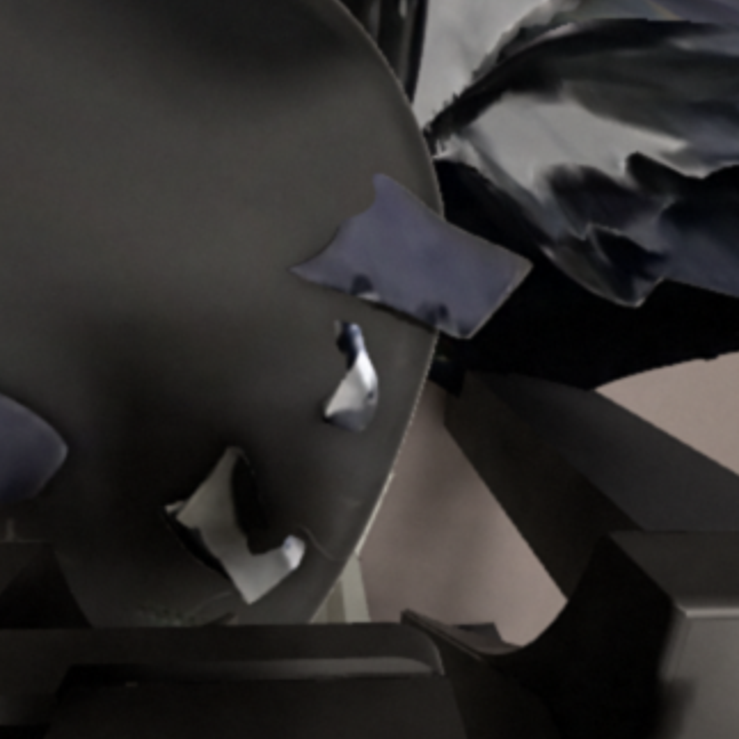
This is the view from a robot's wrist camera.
Q: Distance, the dark blue scrap near 412,259 to the spot at pixel 509,330? A rough figure will do.
A: around 44cm
Q: Distance, the small scrap near 353,412 to the spot at pixel 108,554? A rough figure will do.
A: around 16cm
Q: Distance, the spot at pixel 78,442 to the fabric scrap near 207,536? A rough figure will do.
A: around 8cm
Q: Distance, the spot at pixel 266,140 to the spot at pixel 724,419? A rough figure will do.
A: around 104cm
Q: Distance, the spot at pixel 124,261 to the spot at pixel 682,353? A rough figure will do.
A: around 50cm
Q: If you measured from the camera, how much farther would the spot at pixel 509,330 be than the small scrap near 353,412? A rough figure will do.
A: around 39cm
Q: Looking at this photo, is the dark blue scrap near 412,259 farther from the camera than the spot at pixel 724,419? Write 1 for yes and 0 for no.
A: 0
